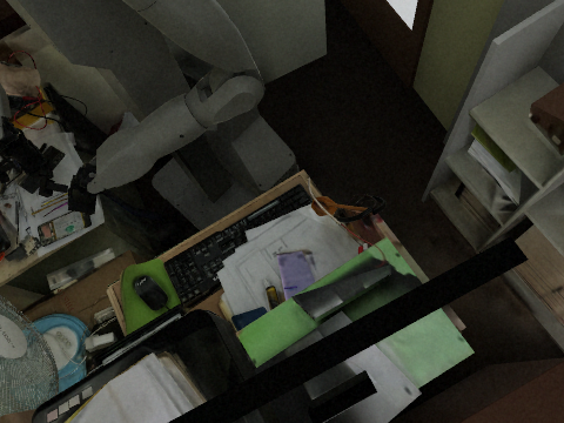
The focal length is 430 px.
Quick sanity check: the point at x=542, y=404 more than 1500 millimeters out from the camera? no
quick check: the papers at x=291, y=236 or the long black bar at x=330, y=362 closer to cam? the long black bar
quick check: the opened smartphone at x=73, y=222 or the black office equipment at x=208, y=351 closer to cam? the black office equipment
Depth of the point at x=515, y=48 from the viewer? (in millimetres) 1148 millimeters
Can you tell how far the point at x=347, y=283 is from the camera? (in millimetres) 835 millimeters
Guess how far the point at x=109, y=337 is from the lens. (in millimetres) 1363 millimeters
